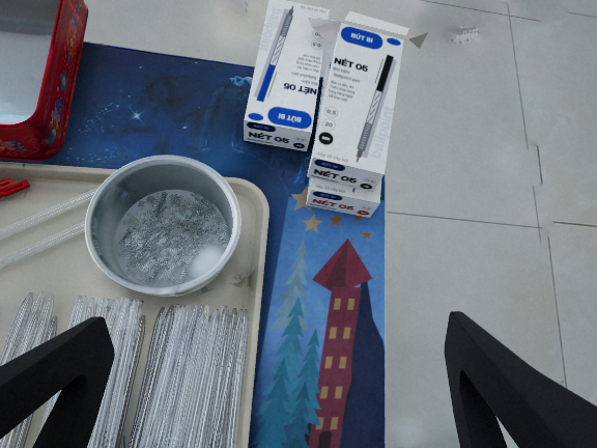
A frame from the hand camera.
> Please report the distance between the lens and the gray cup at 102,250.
37.5 cm
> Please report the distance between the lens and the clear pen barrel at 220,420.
36.4 cm
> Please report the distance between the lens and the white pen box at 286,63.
47.4 cm
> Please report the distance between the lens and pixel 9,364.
10.0 cm
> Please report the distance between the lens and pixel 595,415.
7.1 cm
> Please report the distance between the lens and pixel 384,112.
42.3 cm
